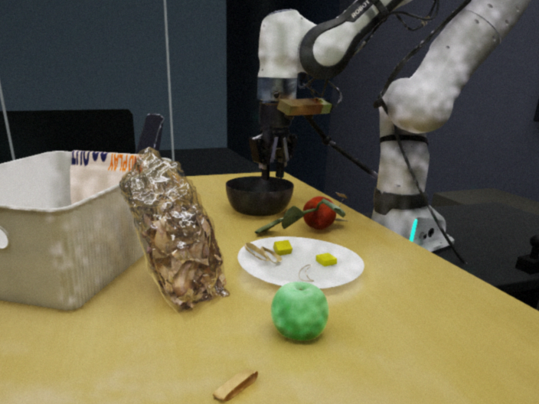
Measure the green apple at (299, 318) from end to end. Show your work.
Actual span ~ 7.8 cm
Endpoints: (299, 281), (299, 340)
Span in pixels = 340 - 281 = 59 px
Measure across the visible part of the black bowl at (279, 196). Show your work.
Actual span ~ 15.6 cm
Endpoints: (227, 196), (291, 196)
Span in pixels = 291 - 227 = 64 px
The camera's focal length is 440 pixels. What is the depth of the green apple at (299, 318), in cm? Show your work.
Depth = focal length * actual span / span in pixels = 440 * 7.8 / 59 = 58.2 cm
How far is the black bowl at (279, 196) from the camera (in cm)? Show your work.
Depth = focal length * actual span / span in pixels = 440 * 15.6 / 64 = 107.2 cm
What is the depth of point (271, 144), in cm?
101.0
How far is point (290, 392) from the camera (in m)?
0.491
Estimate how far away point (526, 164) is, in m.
2.372
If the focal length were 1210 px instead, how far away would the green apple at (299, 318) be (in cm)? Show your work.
Depth = focal length * actual span / span in pixels = 1210 * 7.8 / 59 = 160.0 cm
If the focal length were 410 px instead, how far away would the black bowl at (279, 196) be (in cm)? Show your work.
Depth = focal length * actual span / span in pixels = 410 * 15.6 / 64 = 99.9 cm
